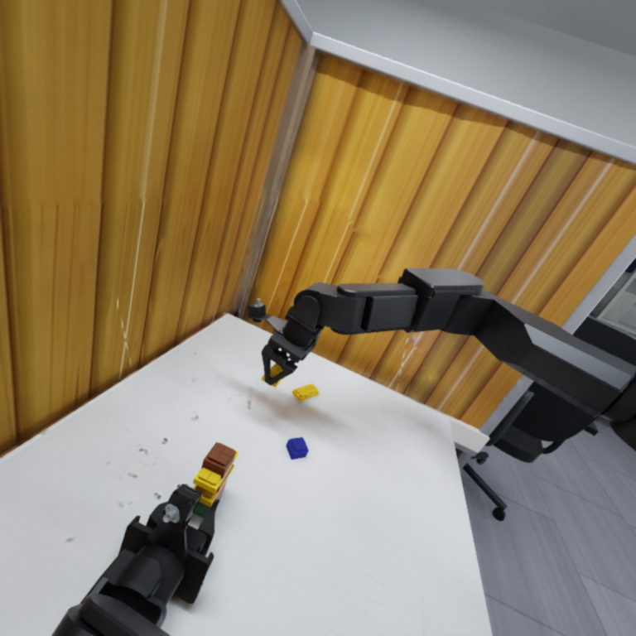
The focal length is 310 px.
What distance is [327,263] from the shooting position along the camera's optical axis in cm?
93.6

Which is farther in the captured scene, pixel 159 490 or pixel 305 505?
pixel 305 505

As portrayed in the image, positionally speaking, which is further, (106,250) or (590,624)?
(590,624)

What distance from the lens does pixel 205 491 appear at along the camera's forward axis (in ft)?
1.364

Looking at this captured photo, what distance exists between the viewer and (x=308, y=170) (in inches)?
33.75

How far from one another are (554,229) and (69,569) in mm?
1062

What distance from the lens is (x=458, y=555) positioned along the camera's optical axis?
543mm

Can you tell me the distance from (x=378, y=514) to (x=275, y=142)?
0.880 metres

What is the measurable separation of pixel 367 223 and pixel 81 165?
0.651 metres

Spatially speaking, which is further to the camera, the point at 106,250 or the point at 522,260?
the point at 522,260

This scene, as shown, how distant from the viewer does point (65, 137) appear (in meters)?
0.342

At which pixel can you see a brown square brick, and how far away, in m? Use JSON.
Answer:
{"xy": [218, 462], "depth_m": 0.407}

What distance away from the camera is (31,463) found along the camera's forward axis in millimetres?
438

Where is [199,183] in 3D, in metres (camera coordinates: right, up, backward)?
(-0.225, 0.255, -0.591)

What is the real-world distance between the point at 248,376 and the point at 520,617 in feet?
4.933

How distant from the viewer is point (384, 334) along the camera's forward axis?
0.956 meters

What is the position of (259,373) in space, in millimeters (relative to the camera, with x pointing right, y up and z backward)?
(-146, -138, -783)

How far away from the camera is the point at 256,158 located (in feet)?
2.495
